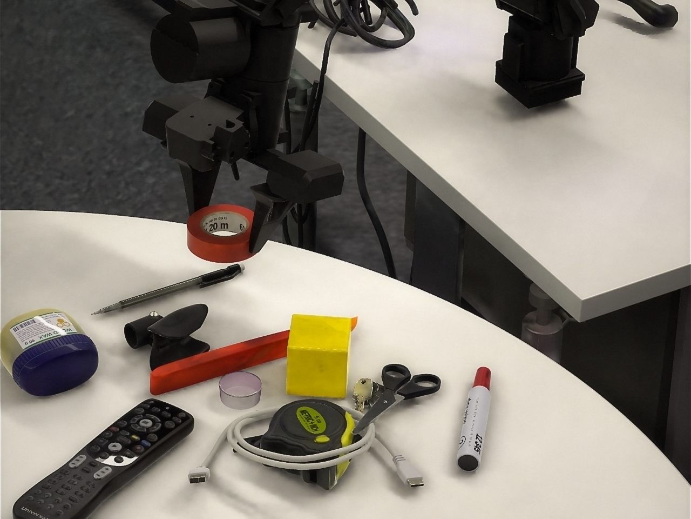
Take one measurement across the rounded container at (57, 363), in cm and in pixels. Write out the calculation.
True span: about 7.5 cm
Edge pixels: (22, 314), (71, 388)
Span in pixels = sqrt((71 - 22)^2 + (388 - 314)^2) = 89 px
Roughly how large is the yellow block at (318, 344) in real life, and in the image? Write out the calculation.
True span: about 6.8 cm
Edge pixels: (315, 396), (321, 315)
Span in pixels = sqrt((321 - 315)^2 + (396 - 315)^2) = 81 px
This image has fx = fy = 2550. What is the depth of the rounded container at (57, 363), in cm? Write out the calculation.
Distance from the camera = focal length * true span / span in pixels = 2550 * 7.5 / 89 = 214.9 cm
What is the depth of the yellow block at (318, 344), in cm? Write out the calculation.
Distance from the camera = focal length * true span / span in pixels = 2550 * 6.8 / 81 = 214.1 cm
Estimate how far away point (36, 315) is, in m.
2.12
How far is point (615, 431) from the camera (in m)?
2.09
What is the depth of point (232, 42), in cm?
209.3
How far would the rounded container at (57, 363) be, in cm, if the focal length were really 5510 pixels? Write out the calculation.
Distance from the camera = focal length * true span / span in pixels = 5510 * 7.5 / 89 = 464.3 cm
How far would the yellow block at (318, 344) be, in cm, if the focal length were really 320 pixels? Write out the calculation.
Distance from the camera = focal length * true span / span in pixels = 320 * 6.8 / 81 = 26.9 cm
